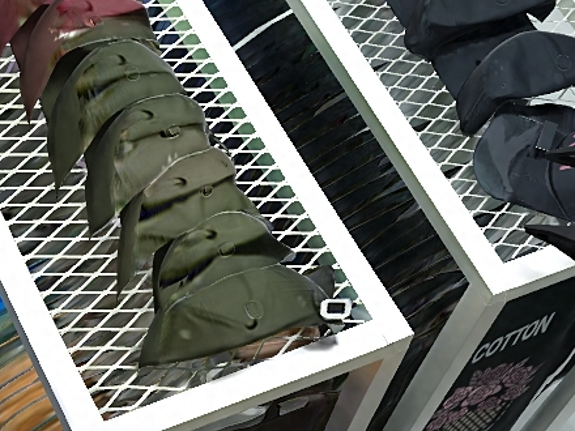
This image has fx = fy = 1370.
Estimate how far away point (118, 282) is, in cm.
146.1
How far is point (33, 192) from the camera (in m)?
1.760
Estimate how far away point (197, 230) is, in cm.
142.6
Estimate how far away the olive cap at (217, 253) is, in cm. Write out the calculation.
Actual span ~ 6.5 cm
Edge pixels: (204, 220), (226, 276)
Span in the image = sqrt((226 - 204)**2 + (276 - 220)**2) = 60 px
Depth = focal length * actual span / span in the image = 1370 * 6.5 / 60 = 148.4 cm
